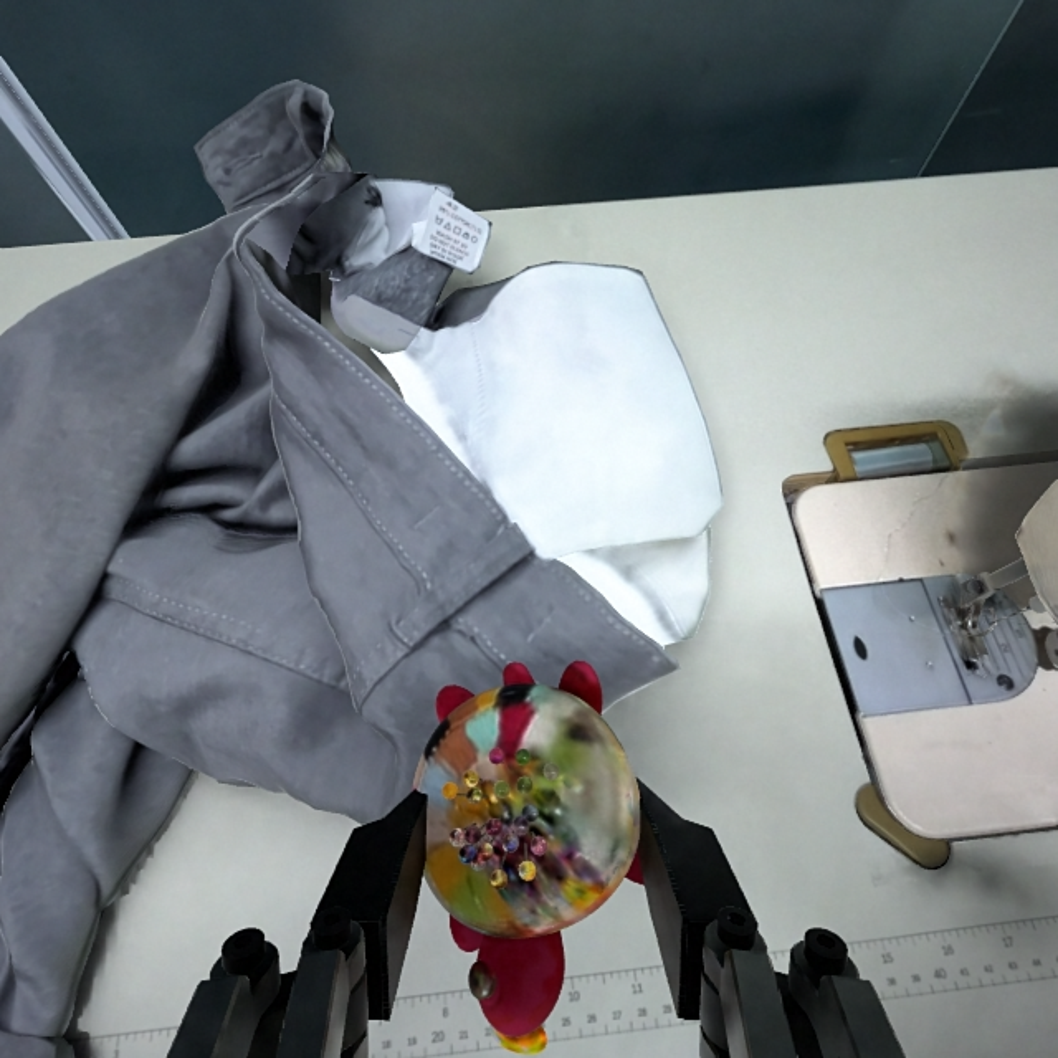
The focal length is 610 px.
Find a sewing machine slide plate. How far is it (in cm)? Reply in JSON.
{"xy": [901, 615], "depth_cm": 30.3}
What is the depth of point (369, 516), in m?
0.258
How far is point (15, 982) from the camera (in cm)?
22.6
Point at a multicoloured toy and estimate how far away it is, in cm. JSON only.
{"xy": [531, 875], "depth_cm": 12.6}
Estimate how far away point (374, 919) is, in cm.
10.6
